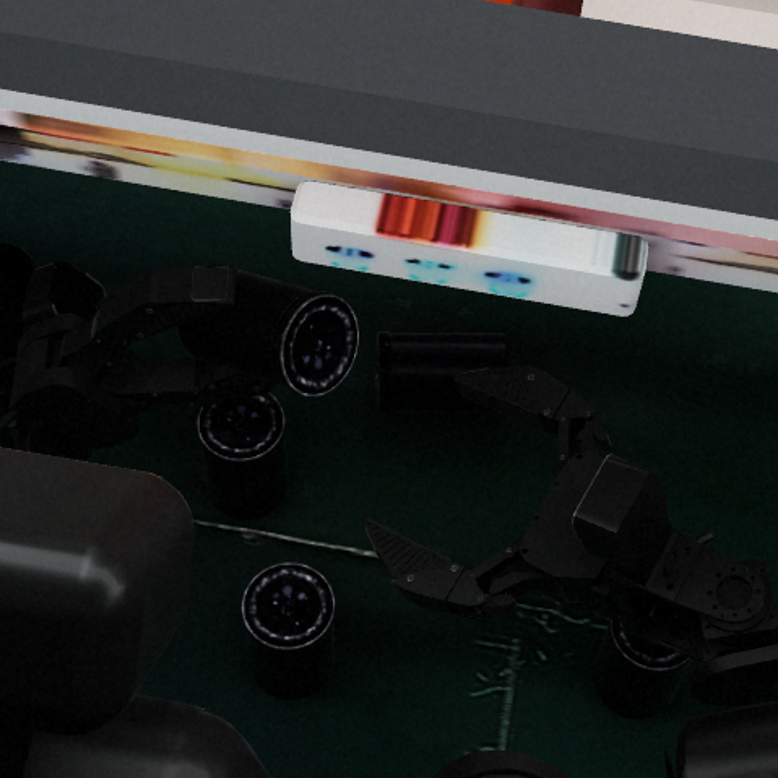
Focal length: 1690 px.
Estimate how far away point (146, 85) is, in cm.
46.7
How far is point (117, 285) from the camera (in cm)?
137.6
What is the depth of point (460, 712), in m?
1.200
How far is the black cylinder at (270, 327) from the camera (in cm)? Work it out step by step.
Real span: about 8.5 cm
Opposite edges: (222, 310), (355, 358)
Apparent span = sqrt((355 - 222)^2 + (358 - 310)^2) = 141 px
Depth = focal length * real span / apparent span = 1690 * 8.5 / 141 = 101.9 cm
